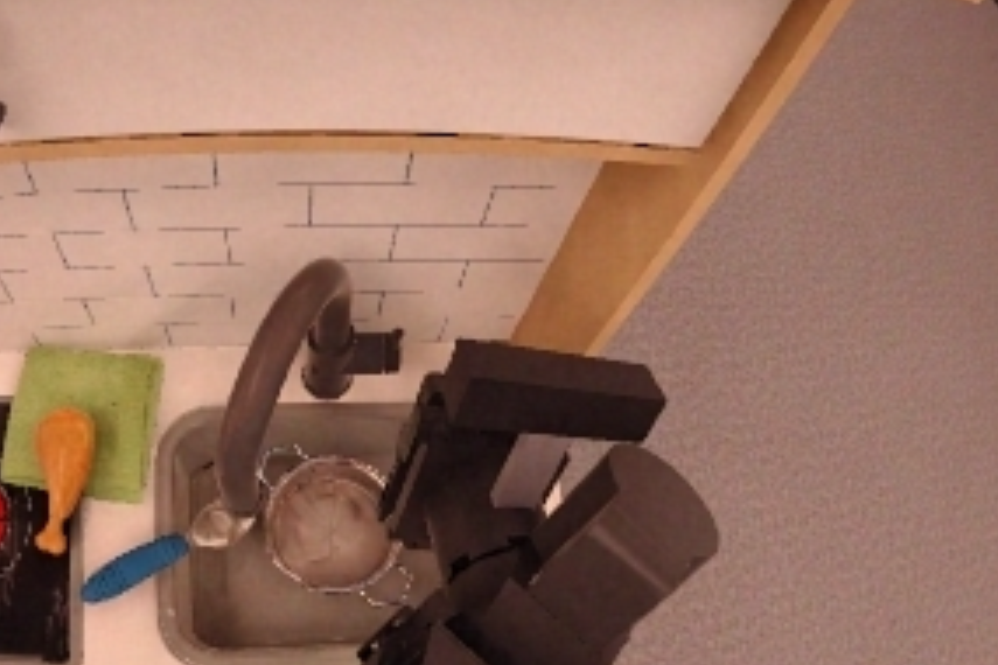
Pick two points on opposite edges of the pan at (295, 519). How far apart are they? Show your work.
Actual size ≈ 10.1 cm
Edge pixels: (317, 590), (353, 459)
Size in pixels = √((353 - 317)² + (590 - 459)²) = 136 px
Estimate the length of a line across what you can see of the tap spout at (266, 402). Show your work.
Actual size ≈ 13.4 cm
Edge pixels: (220, 496), (339, 259)
Size in pixels = √((339 - 220)² + (496 - 259)²) = 265 px
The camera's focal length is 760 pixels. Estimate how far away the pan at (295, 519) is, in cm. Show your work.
Distance = focal length · actual size / size in pixels = 760 · 10.1 / 136 = 56.4 cm
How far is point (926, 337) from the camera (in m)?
1.498
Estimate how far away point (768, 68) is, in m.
0.243
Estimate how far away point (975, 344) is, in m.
1.521
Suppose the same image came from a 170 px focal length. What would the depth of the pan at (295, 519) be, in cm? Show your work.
Distance = focal length · actual size / size in pixels = 170 · 10.1 / 136 = 12.6 cm
